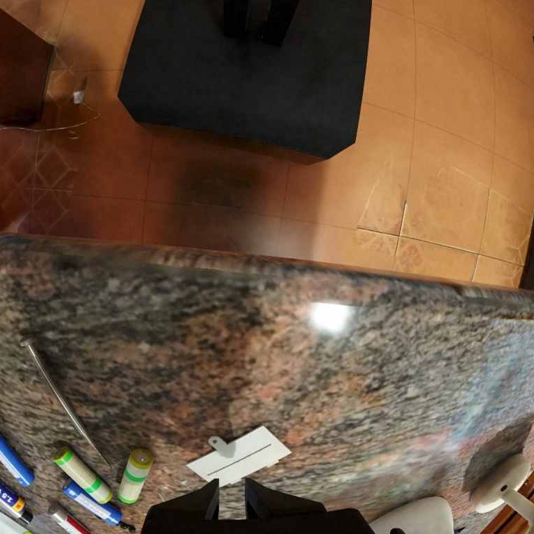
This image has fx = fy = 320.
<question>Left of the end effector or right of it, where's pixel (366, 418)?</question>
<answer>right</answer>
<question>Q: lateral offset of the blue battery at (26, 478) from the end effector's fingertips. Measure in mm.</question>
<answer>left 154 millimetres</answer>
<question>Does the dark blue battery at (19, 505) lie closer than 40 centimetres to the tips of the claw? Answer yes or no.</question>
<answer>yes</answer>
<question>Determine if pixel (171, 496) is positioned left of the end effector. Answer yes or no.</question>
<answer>yes</answer>
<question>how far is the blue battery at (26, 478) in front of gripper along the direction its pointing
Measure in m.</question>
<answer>about 0.029 metres</answer>
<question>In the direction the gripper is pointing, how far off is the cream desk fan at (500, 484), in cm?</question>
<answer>about 3.7 centimetres</answer>
